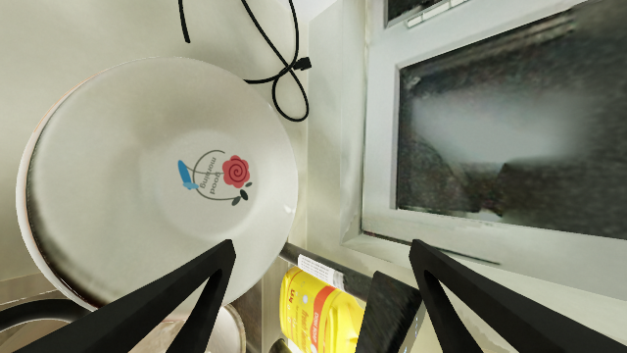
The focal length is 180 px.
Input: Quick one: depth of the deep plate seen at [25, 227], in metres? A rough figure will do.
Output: 0.08
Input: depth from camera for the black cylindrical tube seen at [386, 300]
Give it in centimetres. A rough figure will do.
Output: 21
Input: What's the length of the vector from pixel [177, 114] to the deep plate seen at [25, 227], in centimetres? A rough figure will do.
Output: 10
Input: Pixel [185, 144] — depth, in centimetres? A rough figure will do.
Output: 15
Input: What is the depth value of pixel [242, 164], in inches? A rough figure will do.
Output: 8
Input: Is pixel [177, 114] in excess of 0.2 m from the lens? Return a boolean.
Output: False
